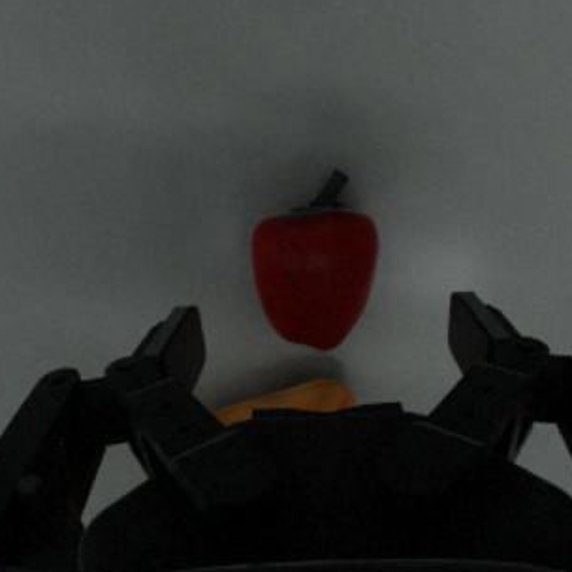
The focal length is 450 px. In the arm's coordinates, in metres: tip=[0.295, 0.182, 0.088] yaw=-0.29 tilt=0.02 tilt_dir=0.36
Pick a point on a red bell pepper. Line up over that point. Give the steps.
Red bell pepper: at (324, 270)
Where the gripper would land: (322, 280)
Offset right in the picture ≈ 0.000 m
Offset up in the picture ≈ 0.005 m
Picture right, in the arm's axes = (cos(yaw), sin(yaw)) = (cos(-0.29), sin(-0.29)) = (0.958, -0.286)
Picture up, in the arm's axes = (-sin(yaw), cos(yaw)) = (0.286, 0.958)
Move = offset right × picture right + offset up × picture up = 0.000 × (0.958, -0.286) + 0.005 × (0.286, 0.958) = (0.001, 0.005) m
Target = tip + move = (0.295, 0.182) + (0.001, 0.005) = (0.296, 0.187) m
Distance to move = √(0.001² + 0.005²) = 0.005 m
Already lined up (within 0.02 m)? 0.005 < 0.02, so yes
